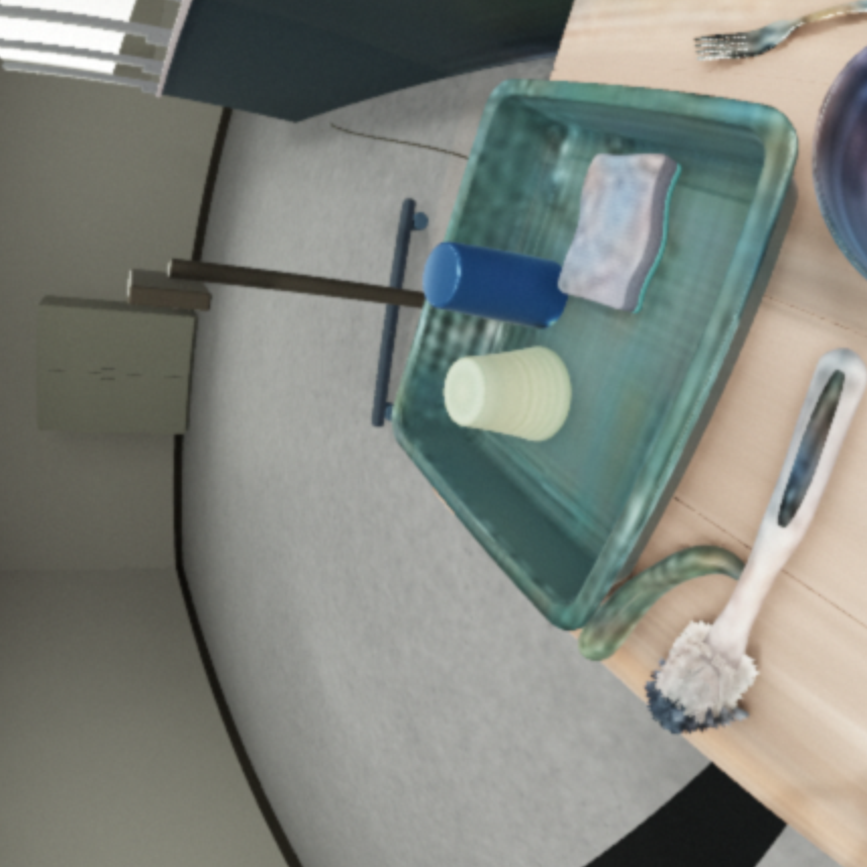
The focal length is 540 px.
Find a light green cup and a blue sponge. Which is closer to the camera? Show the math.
Light green cup: at (538, 409), depth ≈ 41.2 cm
Blue sponge: at (623, 184), depth ≈ 36.1 cm
Depths: 36.1 < 41.2
Answer: blue sponge
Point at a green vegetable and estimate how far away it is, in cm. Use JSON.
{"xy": [643, 587], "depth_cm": 33.9}
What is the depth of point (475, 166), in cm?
43.2
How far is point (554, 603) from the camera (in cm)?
33.9
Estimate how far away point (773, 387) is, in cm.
30.2
